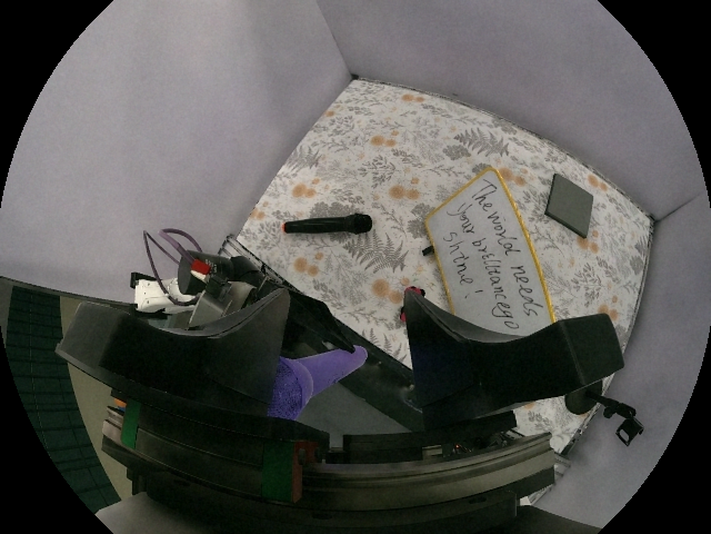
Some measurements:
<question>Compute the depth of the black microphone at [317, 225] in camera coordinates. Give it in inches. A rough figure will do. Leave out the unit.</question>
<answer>23</answer>
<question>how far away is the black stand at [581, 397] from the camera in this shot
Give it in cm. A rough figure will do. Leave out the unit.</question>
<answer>34</answer>
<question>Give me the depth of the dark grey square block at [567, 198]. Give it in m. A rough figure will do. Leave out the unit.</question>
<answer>0.44</answer>
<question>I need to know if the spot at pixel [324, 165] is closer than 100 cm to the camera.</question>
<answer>Yes.</answer>
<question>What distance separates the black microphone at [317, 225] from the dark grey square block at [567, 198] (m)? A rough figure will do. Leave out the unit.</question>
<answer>0.64</answer>
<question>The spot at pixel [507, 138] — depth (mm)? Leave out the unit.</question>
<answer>527</answer>
